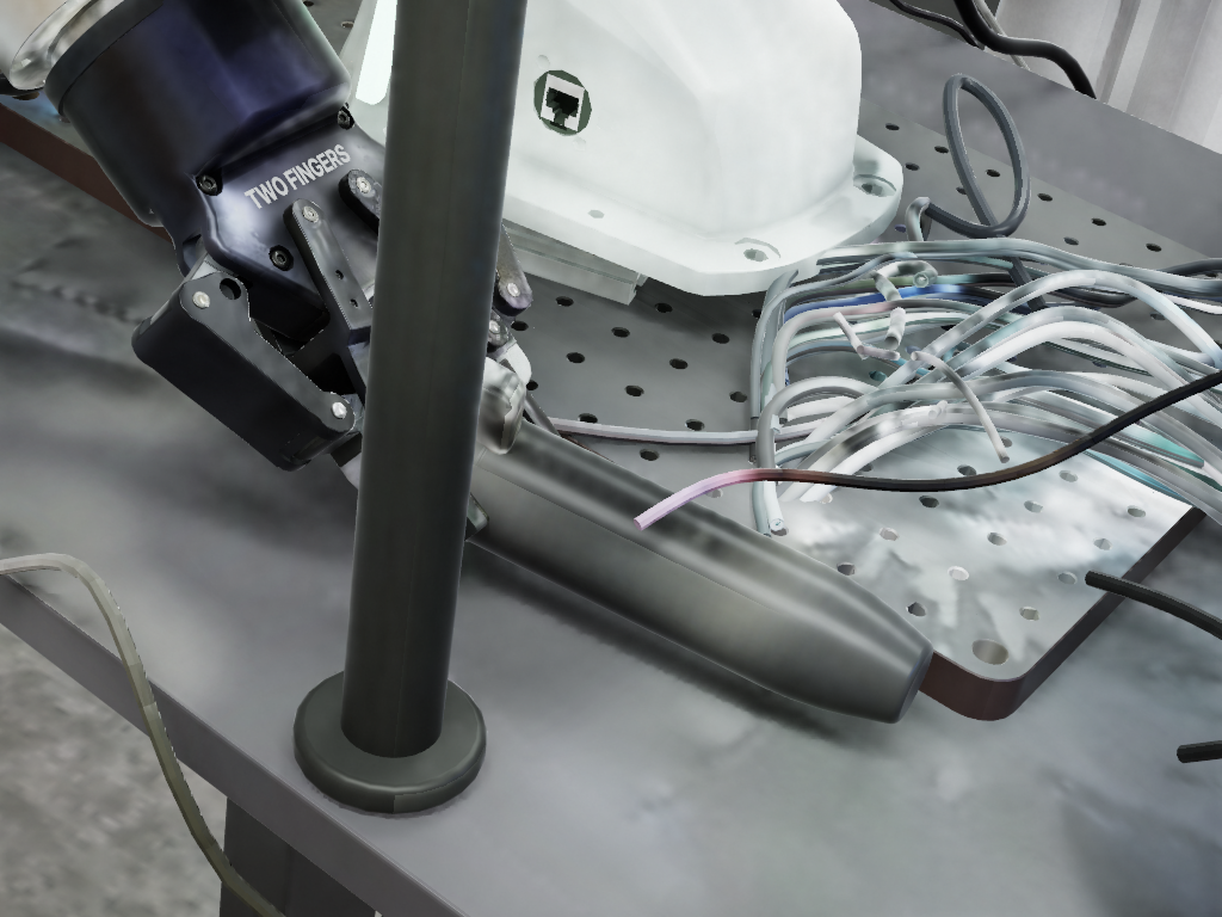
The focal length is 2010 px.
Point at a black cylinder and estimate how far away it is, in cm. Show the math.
Pixel: (875, 654)
Endpoints: (640, 626), (711, 510)
Size in the image = sqrt((711 - 640)^2 + (626 - 510)^2) = 136 px
True size: about 3.9 cm
Distance from the camera = focal length * true size / size in the image = 2010 * 3.9 / 136 = 57.6 cm
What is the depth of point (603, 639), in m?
0.590
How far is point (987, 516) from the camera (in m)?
0.644
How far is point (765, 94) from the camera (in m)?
0.681
